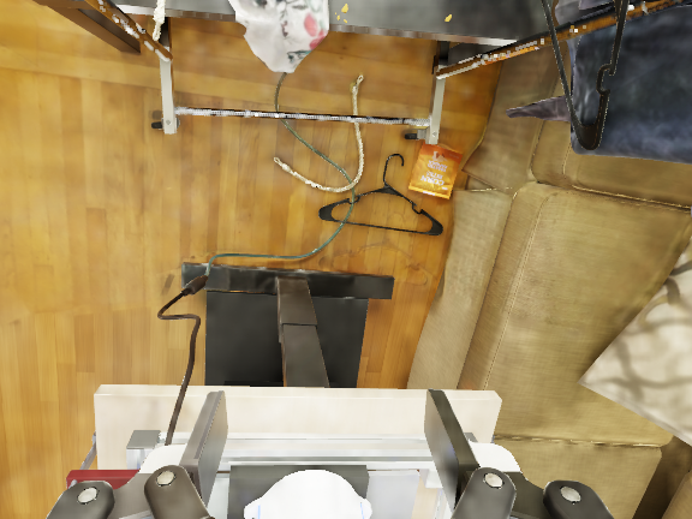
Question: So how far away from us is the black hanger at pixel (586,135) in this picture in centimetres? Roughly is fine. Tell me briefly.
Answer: The camera is 64 centimetres from the black hanger at pixel (586,135).

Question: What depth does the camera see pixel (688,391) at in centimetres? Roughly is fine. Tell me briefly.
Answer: Approximately 93 centimetres.

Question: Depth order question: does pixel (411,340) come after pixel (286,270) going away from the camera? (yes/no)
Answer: Yes

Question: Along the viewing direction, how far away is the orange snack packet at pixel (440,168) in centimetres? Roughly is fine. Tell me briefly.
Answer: The depth is 126 centimetres.

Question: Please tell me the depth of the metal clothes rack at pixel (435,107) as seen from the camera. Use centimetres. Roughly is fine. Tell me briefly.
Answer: It's about 112 centimetres away.

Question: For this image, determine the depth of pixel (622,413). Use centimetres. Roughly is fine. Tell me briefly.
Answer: Somewhere near 110 centimetres.

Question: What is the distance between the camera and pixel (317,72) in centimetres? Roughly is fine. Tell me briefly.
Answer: Depth: 114 centimetres.

